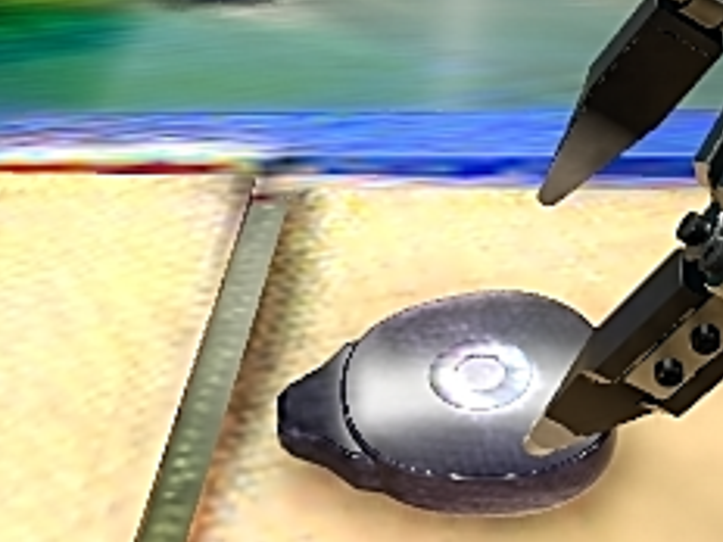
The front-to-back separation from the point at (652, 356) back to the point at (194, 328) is fourteen centimetres.
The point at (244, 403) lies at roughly thirty-two centimetres from the camera.
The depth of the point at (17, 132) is forty-four centimetres.
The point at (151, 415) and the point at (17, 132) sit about sixteen centimetres from each other.
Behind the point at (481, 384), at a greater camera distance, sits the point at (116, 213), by ten centimetres.
